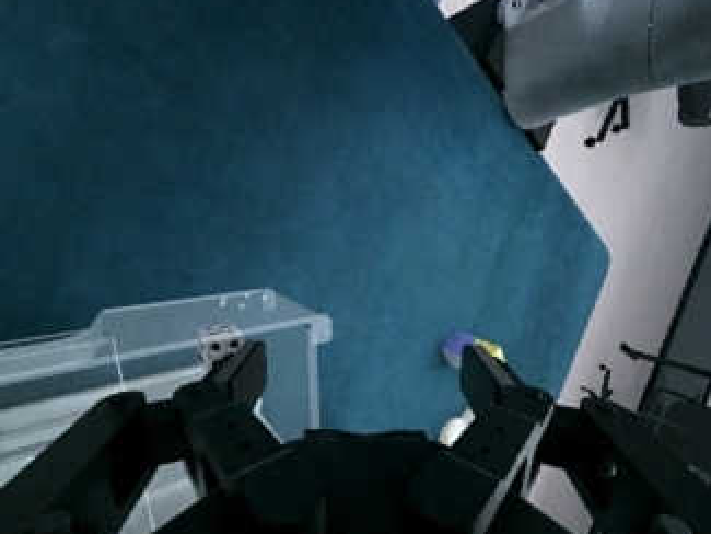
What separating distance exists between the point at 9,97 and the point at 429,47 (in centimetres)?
34.0

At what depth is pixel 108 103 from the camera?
9.11 inches

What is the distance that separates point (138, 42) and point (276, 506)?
0.940 ft

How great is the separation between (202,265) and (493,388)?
0.781ft

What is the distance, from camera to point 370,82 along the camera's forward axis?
0.34 metres

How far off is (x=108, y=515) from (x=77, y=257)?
20.8 cm

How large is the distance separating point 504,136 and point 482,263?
16.9 cm

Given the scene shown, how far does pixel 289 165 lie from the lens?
30.2 centimetres

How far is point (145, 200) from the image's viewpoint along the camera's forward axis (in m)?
0.25

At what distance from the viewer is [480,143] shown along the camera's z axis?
17.16 inches

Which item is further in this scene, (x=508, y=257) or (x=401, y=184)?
(x=508, y=257)

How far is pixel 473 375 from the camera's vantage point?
0.12 meters

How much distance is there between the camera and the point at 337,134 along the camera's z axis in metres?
0.32

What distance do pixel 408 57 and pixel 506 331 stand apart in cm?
42.0

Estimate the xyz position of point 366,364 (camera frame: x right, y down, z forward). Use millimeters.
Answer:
(14, 119, 381)

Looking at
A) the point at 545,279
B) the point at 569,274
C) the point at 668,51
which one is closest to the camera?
the point at 668,51

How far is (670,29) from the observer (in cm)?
31.0

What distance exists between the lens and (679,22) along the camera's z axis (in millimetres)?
304

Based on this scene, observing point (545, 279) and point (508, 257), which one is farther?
point (545, 279)

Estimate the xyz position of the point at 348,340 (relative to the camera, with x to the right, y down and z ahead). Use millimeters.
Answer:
(-6, 85, 362)

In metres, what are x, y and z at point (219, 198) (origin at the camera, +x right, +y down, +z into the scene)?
(-0.104, -0.049, 0.273)

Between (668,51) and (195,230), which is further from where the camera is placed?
(668,51)

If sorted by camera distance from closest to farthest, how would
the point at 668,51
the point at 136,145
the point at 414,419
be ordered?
1. the point at 136,145
2. the point at 668,51
3. the point at 414,419
